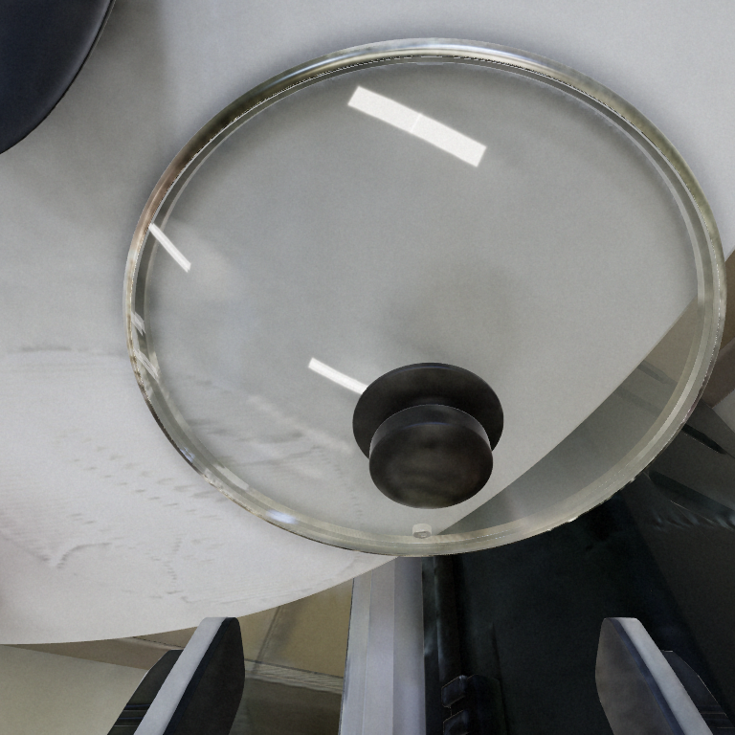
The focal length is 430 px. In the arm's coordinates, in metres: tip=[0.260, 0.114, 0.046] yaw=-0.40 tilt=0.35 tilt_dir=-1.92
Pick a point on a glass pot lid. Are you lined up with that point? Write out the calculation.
Glass pot lid: pixel (515, 338)
Where the gripper would land: (413, 469)
Gap right in the image: about 0.037 m
Gap up in the image: about 0.034 m
Image right, in the arm's axes = (cos(yaw), sin(yaw)) = (cos(-0.40), sin(-0.40)) = (0.921, -0.389)
Image up, in the arm's axes = (-sin(yaw), cos(yaw)) = (0.389, 0.921)
Move = gap right * image right + gap up * image up = 0.037 * (0.921, -0.389) + 0.034 * (0.389, 0.921) = (0.047, 0.017) m
Target = tip + move = (0.260, 0.114) + (0.047, 0.017) = (0.307, 0.131) m
Distance to move = sqrt(0.047^2 + 0.017^2) = 0.050 m
Lined up (within 0.02 m)? 0.050 >= 0.02, so no
